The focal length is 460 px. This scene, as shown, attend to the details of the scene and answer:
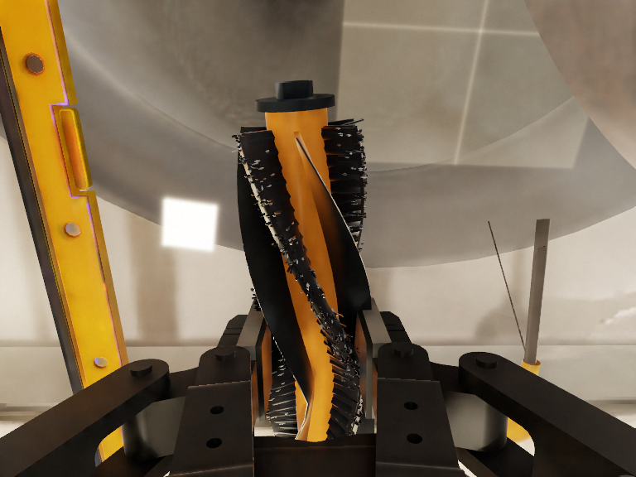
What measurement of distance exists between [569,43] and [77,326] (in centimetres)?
16.5

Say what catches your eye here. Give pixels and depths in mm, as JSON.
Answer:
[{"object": "side brush", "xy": [534, 298], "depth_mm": 162}]

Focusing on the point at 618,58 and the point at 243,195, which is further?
the point at 243,195

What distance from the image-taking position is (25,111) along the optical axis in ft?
0.412

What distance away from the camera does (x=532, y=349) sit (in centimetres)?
16.7

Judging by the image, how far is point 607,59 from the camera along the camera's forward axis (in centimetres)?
10.5

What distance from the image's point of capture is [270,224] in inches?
4.57

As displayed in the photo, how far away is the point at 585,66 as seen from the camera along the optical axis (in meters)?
0.115

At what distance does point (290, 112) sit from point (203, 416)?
0.072 metres

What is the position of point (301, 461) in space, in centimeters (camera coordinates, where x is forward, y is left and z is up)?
(7.7, 0.3, -3.7)

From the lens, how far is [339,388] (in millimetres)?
144

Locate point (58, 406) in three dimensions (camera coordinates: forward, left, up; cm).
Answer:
(9.2, 5.2, -3.4)

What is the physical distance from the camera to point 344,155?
12.0 centimetres

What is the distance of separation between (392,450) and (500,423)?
46 millimetres

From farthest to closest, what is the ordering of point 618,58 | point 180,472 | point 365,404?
point 365,404, point 618,58, point 180,472

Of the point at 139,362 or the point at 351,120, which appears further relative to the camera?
the point at 351,120

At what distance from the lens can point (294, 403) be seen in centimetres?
15.2

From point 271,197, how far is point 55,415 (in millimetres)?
65
